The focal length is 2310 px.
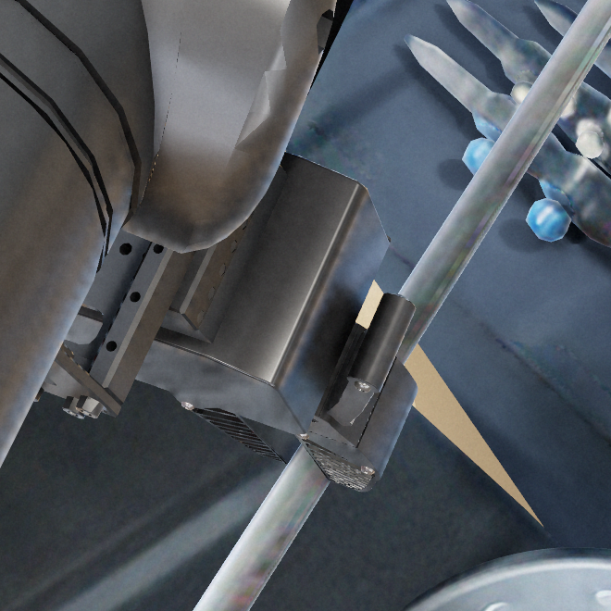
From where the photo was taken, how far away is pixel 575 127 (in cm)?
107.3

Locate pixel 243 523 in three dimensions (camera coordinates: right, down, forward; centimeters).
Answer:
(-2.3, 8.1, 86.0)

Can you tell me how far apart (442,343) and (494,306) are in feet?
0.101

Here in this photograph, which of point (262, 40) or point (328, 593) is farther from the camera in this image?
point (328, 593)

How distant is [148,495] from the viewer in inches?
34.37

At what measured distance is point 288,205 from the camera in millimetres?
535

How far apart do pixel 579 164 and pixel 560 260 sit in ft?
0.146

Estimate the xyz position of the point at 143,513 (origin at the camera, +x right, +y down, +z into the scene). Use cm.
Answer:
(-6.1, 7.8, 86.8)

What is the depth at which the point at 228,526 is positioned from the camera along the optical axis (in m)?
0.861

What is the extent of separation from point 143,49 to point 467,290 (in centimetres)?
71.4

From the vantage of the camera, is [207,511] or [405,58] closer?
[207,511]

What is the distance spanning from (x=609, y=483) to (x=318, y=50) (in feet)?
2.101

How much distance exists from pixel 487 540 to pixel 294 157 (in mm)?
335

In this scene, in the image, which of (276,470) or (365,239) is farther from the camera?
(276,470)

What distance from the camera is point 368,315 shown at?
1.625 meters

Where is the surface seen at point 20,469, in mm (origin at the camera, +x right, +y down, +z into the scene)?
(-109, 63, 888)

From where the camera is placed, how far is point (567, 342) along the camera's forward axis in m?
1.014

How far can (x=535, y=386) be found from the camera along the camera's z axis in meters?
1.003

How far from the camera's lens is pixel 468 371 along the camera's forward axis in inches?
39.77

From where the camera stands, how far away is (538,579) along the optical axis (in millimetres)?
790

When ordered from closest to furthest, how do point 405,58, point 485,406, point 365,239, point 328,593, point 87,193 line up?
point 87,193 → point 365,239 → point 328,593 → point 485,406 → point 405,58

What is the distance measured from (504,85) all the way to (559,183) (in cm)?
9.5

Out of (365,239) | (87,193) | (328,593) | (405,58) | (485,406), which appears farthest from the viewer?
(405,58)
